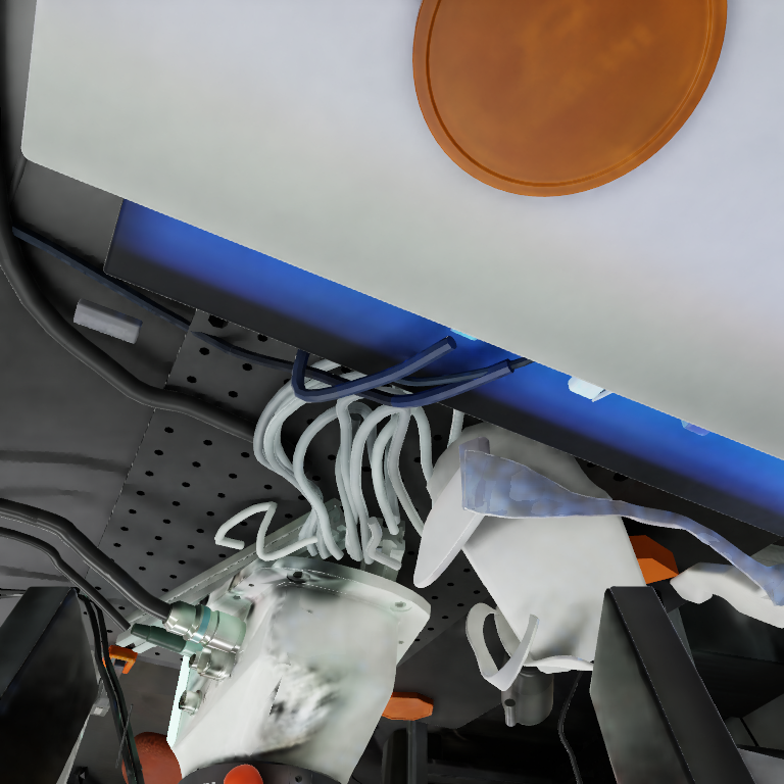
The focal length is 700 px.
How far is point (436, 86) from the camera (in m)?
0.156
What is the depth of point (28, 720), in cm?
8.8
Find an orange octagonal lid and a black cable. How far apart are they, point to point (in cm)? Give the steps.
Orange octagonal lid: at (414, 711), depth ≈ 77.8 cm
Black cable: at (157, 611), depth ≈ 46.8 cm
Gap across the image ≈ 27.8 cm
Depth gap = 77.8 - 46.8 = 31.0 cm
Total distance = sqrt(gap across the image^2 + depth gap^2) = sqrt(27.8^2 + 31.0^2) = 41.6 cm
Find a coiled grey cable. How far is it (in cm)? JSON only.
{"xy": [273, 459], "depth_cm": 42.3}
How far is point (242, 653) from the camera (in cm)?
48.0
